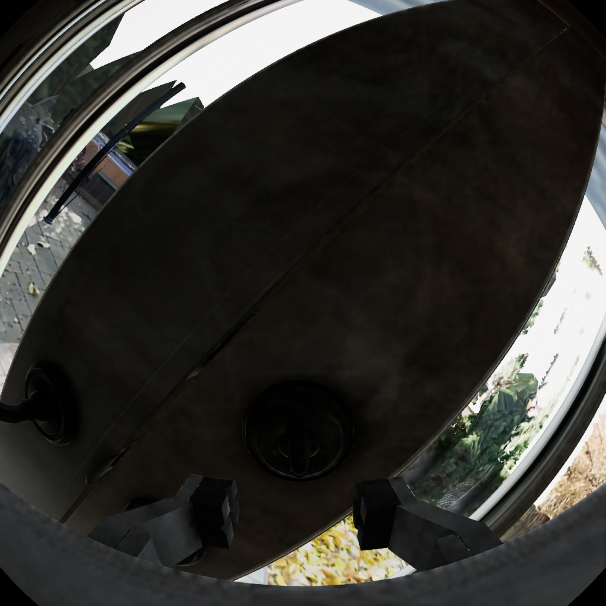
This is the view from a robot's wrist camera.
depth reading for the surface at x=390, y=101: 15.3 centimetres
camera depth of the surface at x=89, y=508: 13.7 centimetres
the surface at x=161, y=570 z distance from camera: 2.5 centimetres
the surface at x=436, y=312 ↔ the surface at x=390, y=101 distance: 14.9 centimetres
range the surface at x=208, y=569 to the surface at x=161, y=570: 20.4 centimetres
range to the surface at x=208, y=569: 13.5 centimetres
